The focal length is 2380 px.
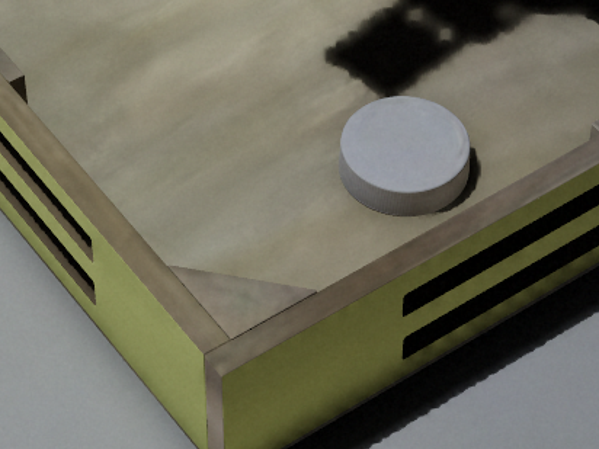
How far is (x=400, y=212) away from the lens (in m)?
0.72

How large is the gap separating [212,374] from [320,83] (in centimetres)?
15.6

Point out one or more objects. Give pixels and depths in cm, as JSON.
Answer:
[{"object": "white lid", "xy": [375, 162], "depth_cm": 71.6}]

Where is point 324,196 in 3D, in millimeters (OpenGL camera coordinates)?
(8, 8, -722)

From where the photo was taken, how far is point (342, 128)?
74.0cm

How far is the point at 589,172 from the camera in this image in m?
0.67

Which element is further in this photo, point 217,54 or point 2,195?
point 217,54

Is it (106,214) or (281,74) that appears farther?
(281,74)

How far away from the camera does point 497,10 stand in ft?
2.54

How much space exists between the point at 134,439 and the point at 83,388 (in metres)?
0.02

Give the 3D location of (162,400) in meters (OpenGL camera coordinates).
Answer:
(-0.039, -0.049, -0.670)

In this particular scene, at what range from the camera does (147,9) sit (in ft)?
2.54

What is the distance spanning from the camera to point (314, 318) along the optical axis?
63.0cm

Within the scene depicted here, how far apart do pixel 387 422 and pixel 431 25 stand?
15.6cm

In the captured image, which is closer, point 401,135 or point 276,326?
point 276,326

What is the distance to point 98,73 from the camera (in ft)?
2.48

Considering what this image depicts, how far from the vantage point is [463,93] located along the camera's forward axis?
0.75m
